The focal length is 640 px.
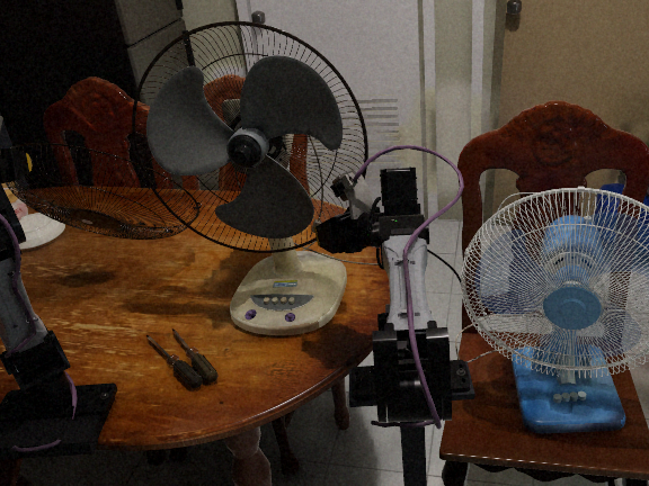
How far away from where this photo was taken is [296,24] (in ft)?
8.911

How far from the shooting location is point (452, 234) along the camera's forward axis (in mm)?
2947

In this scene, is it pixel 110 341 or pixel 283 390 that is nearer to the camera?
pixel 283 390

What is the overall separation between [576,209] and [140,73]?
1.767 metres

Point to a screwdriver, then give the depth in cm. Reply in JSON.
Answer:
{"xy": [188, 371], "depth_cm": 117.3}

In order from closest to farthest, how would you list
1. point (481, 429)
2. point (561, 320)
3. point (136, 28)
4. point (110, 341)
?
1. point (561, 320)
2. point (110, 341)
3. point (481, 429)
4. point (136, 28)

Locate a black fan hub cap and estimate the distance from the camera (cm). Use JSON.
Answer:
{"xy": [248, 153], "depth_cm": 111.0}

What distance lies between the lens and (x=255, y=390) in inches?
45.03

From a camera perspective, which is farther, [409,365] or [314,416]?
[314,416]

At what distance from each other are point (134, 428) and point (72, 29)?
188.5 cm

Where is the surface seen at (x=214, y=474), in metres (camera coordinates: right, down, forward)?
(-0.328, 0.693, 1.922)

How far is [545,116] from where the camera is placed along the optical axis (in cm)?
141.0

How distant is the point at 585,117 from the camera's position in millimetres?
1392

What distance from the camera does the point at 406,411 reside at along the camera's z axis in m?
0.768

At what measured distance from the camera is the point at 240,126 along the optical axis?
118.8cm

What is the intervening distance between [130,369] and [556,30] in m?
2.103

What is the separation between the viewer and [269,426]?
2057 mm

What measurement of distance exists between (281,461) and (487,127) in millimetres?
1693

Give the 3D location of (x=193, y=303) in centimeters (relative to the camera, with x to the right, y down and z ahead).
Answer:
(-28.5, 13.1, 139.9)
